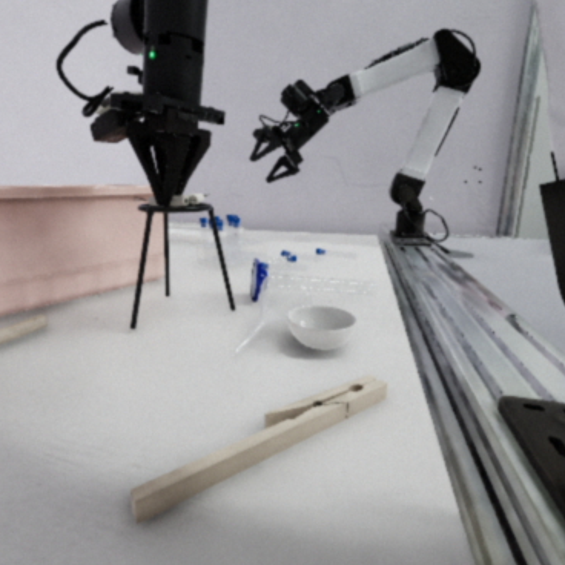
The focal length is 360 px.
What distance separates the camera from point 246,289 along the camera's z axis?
518 millimetres

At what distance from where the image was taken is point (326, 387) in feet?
0.94

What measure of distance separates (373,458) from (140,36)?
1.343 ft

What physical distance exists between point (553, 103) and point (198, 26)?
0.958 ft

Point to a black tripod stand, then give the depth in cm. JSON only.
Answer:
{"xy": [151, 211], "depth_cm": 35.0}

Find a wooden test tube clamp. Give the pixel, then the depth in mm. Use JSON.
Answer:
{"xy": [306, 422], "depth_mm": 225}

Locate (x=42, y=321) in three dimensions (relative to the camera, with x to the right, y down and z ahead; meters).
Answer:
(-0.251, 0.040, 0.352)

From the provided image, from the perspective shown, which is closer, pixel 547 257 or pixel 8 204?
pixel 8 204

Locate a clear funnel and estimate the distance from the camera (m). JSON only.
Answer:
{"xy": [275, 303], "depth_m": 0.365}

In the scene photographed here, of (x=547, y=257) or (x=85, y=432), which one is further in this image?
(x=547, y=257)

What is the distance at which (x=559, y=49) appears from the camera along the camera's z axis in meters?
0.13

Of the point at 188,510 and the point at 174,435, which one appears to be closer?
the point at 188,510

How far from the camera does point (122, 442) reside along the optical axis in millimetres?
214

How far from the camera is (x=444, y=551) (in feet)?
0.56

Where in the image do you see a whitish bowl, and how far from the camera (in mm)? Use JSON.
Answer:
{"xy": [329, 320], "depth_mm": 379}

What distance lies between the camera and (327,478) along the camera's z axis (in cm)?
20.3

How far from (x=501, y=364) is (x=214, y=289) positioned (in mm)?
343

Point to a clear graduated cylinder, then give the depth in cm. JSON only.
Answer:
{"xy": [320, 284], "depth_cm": 48.0}

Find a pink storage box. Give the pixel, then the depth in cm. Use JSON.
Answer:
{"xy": [75, 226], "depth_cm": 41.3}

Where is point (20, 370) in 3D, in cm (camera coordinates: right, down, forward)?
(-21.8, 7.2, 28.1)

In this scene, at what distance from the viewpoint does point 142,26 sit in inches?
12.79

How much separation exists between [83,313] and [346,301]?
32.5cm

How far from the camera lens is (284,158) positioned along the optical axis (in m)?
0.94
